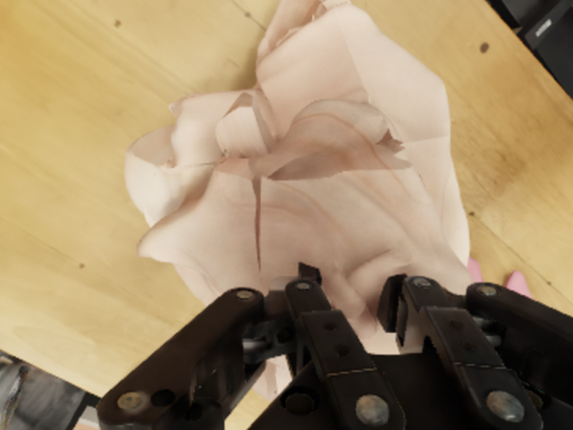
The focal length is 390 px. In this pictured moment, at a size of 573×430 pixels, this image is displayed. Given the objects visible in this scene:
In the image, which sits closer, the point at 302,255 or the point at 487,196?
the point at 302,255

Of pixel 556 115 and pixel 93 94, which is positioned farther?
pixel 556 115

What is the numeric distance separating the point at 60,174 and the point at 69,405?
5.060 feet

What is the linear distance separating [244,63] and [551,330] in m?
0.337

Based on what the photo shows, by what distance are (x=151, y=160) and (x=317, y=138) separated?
0.362 feet

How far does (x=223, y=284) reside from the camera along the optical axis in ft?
0.532

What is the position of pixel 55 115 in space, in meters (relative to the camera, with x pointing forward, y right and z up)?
(0.372, -0.216, 0.092)

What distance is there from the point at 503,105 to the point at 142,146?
0.350 m

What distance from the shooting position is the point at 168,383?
0.269 feet

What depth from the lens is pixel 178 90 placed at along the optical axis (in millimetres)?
375

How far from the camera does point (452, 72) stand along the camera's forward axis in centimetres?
39.2

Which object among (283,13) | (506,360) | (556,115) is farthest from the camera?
(556,115)

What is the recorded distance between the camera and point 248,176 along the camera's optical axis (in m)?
0.160

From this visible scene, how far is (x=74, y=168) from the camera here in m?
0.388

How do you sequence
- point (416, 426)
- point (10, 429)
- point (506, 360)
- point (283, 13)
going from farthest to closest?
1. point (10, 429)
2. point (283, 13)
3. point (506, 360)
4. point (416, 426)

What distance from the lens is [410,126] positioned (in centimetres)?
20.4

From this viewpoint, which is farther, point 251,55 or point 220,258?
point 251,55

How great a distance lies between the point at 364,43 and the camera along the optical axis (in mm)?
216

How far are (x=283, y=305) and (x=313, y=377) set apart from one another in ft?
0.127

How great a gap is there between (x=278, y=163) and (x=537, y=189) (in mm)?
395

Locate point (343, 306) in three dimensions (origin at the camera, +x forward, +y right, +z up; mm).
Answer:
(132, 19, -31)

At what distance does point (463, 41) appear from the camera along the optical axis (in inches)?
15.12

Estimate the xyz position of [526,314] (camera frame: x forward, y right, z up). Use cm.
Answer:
(11.0, 6.7, -2.8)
